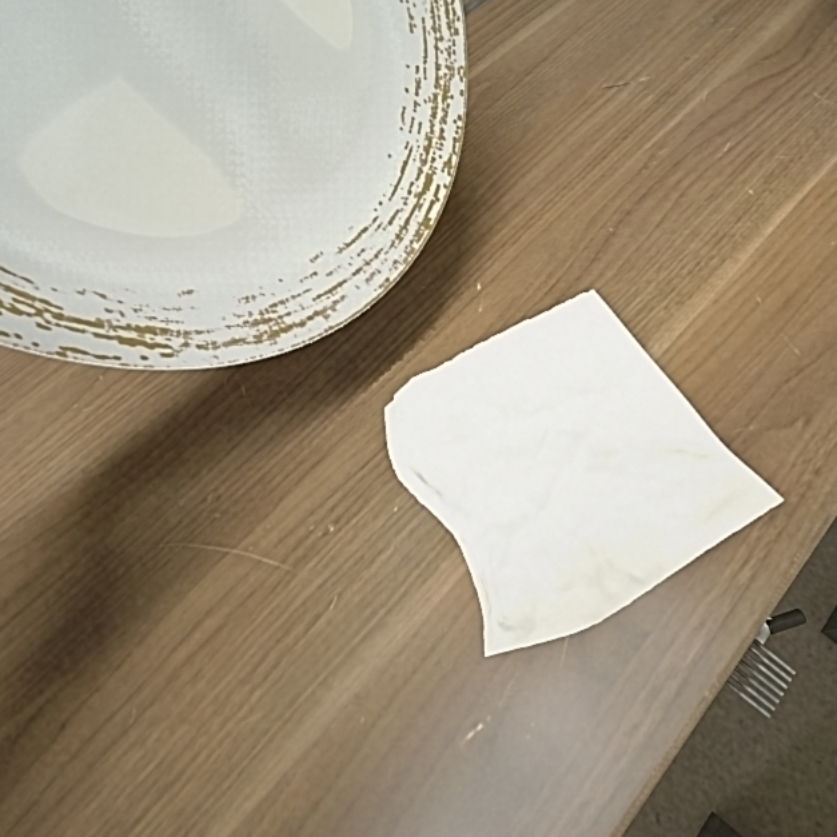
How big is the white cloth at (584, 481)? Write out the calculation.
True size ≈ 15.0 cm
Edge pixels: (506, 330), (642, 593)
Apparent size = √((642 − 506)² + (593 − 330)²) = 296 px
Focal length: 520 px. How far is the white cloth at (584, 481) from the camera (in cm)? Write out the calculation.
Distance from the camera = focal length × true size ÷ apparent size = 520 × 15.0 ÷ 296 = 26.4 cm
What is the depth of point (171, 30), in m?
0.192
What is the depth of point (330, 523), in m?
0.266
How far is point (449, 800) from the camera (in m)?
0.204
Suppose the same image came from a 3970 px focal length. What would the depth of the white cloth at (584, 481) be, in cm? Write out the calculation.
Distance from the camera = focal length × true size ÷ apparent size = 3970 × 15.0 ÷ 296 = 201.2 cm
